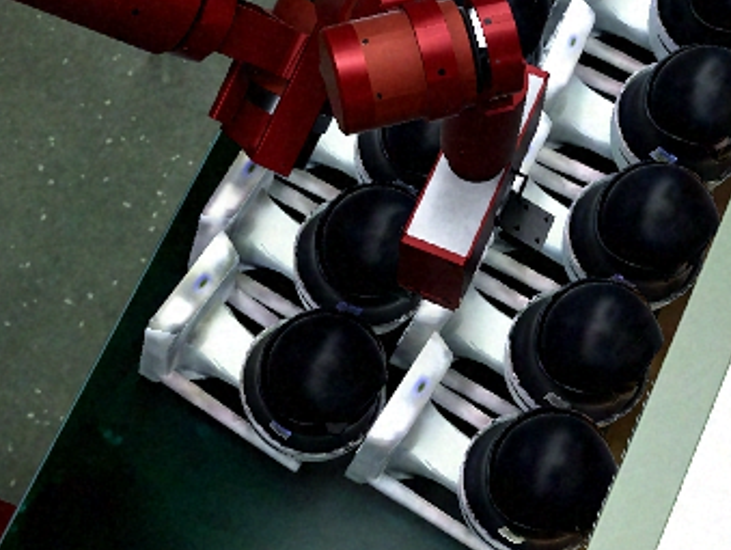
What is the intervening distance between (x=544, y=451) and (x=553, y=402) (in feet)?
0.298

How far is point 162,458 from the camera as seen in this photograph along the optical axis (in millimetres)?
1474

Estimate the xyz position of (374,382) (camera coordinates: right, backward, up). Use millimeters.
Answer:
(6, -1345, -74)

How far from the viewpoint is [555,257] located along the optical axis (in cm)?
151.1

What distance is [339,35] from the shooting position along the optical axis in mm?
1042

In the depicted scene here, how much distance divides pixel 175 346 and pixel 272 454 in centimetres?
11.4

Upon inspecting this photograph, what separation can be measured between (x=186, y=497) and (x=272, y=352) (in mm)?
168

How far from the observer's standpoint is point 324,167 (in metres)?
1.573

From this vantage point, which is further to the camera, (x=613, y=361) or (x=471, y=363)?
(x=471, y=363)

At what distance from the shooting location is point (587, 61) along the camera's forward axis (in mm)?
1613

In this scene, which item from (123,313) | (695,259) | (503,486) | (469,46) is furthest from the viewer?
(123,313)

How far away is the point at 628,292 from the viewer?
1365mm

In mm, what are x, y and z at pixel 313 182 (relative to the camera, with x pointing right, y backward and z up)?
(-40, -1530, 72)

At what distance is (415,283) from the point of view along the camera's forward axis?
1.233 meters

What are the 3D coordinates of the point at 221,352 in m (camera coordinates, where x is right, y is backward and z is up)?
(-0.107, -1.453, -0.057)

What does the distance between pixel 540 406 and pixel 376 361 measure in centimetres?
13.4

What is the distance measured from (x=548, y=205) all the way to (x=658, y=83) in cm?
13.0

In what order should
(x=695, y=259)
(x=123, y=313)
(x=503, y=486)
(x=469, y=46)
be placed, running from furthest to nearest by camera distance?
1. (x=123, y=313)
2. (x=695, y=259)
3. (x=503, y=486)
4. (x=469, y=46)

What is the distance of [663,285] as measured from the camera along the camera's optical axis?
56.29 inches

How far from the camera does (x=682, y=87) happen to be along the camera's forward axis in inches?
55.96

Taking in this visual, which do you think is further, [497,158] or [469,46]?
[497,158]

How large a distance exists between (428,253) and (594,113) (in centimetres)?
40.1

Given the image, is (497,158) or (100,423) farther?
(100,423)
